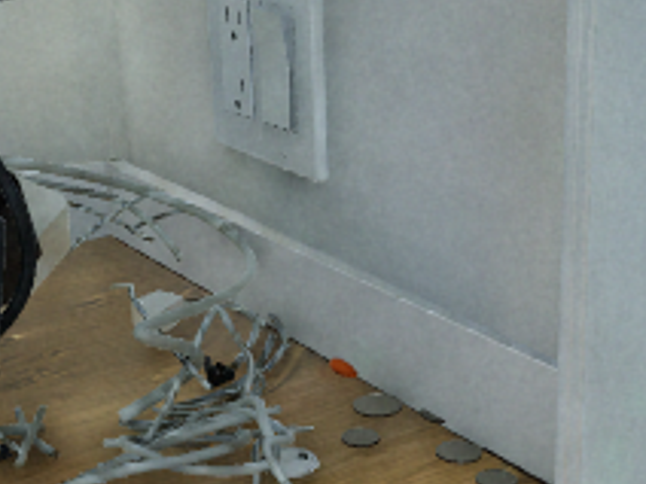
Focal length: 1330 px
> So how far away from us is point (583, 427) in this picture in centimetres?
39.4 cm
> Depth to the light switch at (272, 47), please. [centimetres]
71.0 cm
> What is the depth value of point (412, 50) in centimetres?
62.7 cm
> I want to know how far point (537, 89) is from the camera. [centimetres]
56.0 cm
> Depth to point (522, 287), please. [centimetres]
59.4 cm
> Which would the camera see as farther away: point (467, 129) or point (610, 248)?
point (467, 129)
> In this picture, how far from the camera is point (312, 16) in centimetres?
68.1 cm
